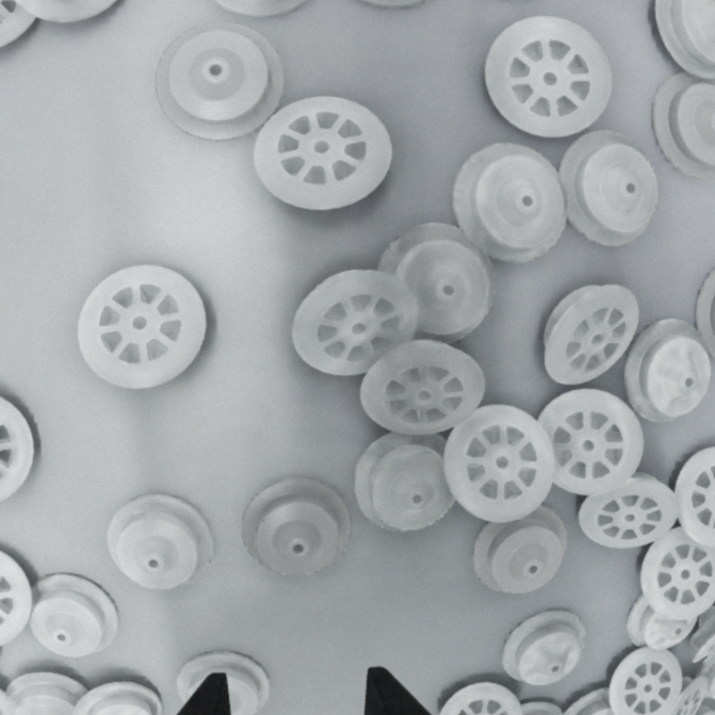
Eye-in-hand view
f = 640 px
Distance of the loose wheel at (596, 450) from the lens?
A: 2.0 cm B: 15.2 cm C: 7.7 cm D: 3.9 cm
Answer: B
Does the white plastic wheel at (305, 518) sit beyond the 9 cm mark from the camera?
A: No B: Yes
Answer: B
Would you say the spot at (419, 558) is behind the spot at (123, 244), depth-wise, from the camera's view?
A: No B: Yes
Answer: B
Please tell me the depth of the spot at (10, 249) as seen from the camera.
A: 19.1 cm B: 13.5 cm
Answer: B
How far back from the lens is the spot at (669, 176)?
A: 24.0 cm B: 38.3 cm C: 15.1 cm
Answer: C
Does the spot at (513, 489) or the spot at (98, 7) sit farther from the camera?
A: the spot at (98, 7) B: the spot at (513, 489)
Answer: B
